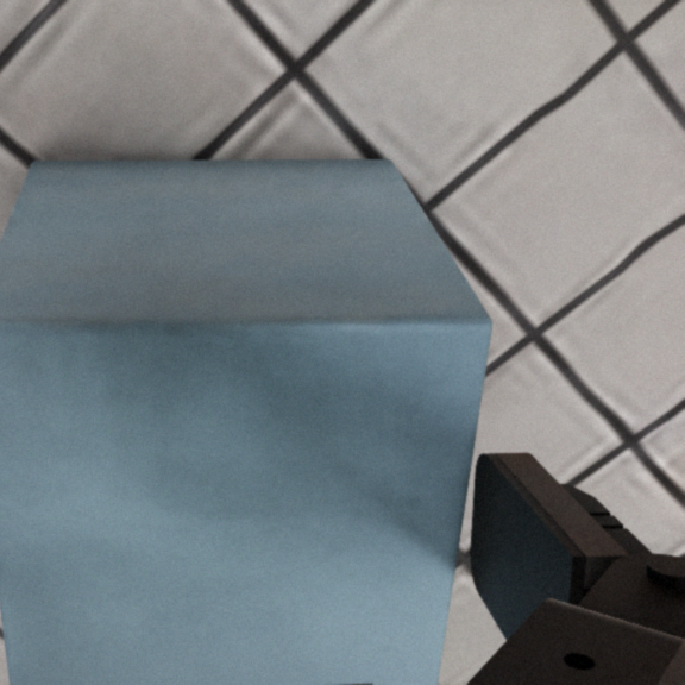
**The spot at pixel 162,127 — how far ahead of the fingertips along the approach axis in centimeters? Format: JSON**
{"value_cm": 4.7}

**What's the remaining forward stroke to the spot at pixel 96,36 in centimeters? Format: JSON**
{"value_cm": 4.3}

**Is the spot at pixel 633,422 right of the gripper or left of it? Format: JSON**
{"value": "right"}

